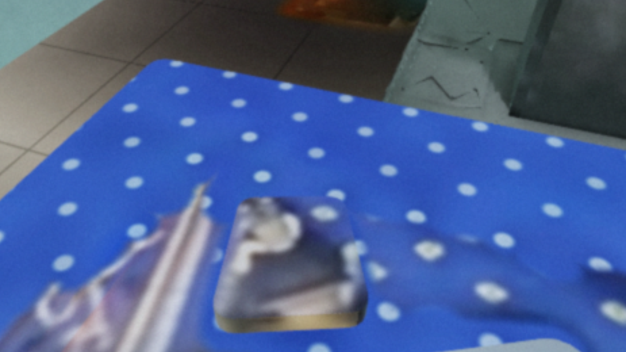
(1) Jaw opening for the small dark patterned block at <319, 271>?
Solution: Roughly 4.3 centimetres.
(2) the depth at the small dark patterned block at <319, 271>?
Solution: Roughly 16.0 centimetres.
